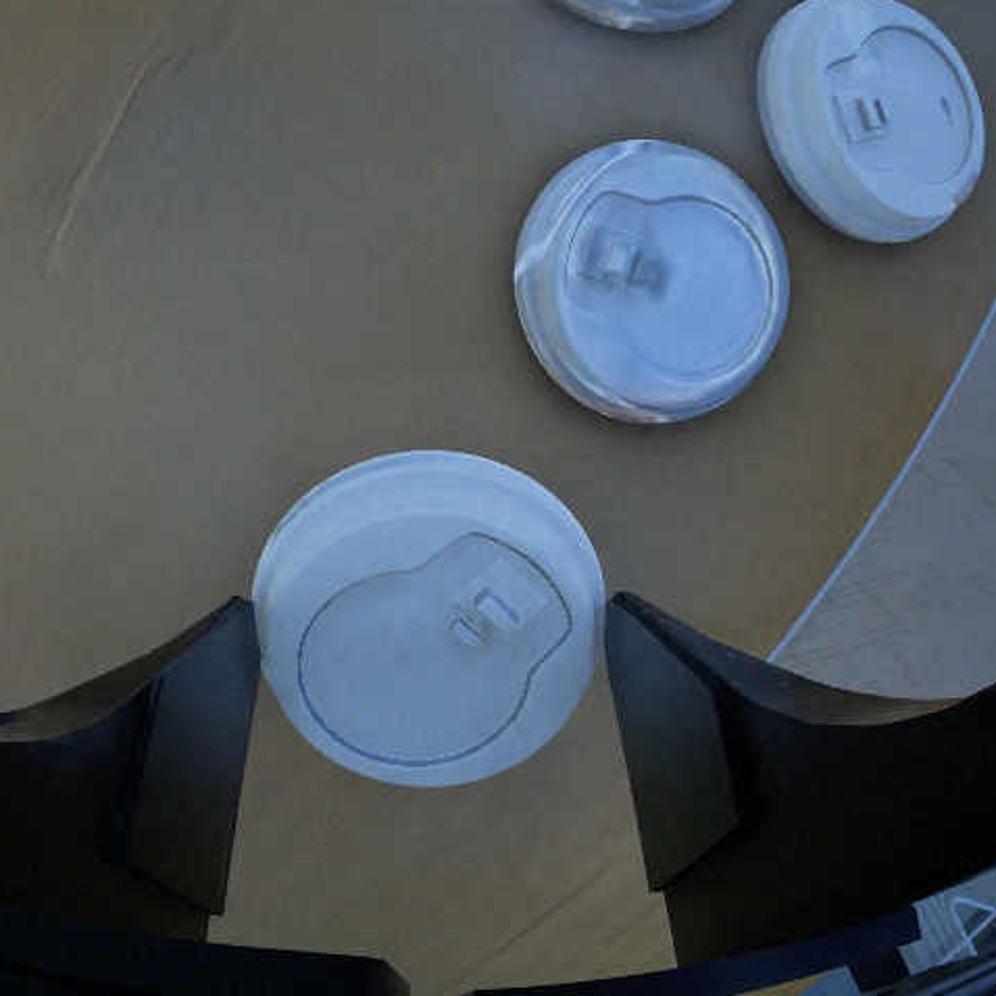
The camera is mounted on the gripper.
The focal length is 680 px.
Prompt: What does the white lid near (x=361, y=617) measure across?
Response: Somewhere near 2.9 in.

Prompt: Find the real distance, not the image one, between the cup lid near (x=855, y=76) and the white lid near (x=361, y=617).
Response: I get 7.6 in.

